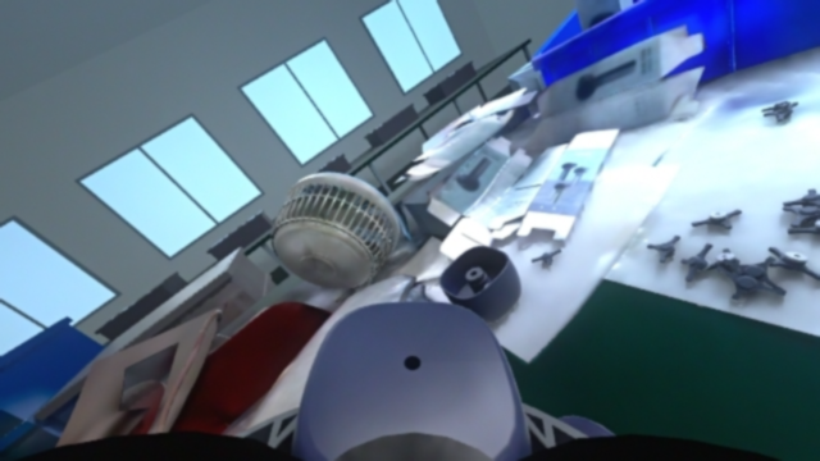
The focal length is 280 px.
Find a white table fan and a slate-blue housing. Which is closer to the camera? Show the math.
White table fan: pixel (326, 260), depth ≈ 48.9 cm
Slate-blue housing: pixel (497, 301), depth ≈ 31.7 cm
Comparison: 31.7 < 48.9
Closer: slate-blue housing
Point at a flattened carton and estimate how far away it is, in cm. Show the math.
Pixel: (464, 137)
Edges: (393, 183), (516, 109)
Size in the image = √((516 − 393)² + (183 − 109)²) = 144 px
Real size ≈ 33.1 cm
Depth = focal length × real size / size in the image = 280 × 33.1 / 144 = 64.4 cm
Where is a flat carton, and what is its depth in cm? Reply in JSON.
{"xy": [559, 213], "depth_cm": 40.5}
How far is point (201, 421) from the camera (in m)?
0.401
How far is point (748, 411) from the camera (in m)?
0.175
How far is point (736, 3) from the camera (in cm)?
41.8
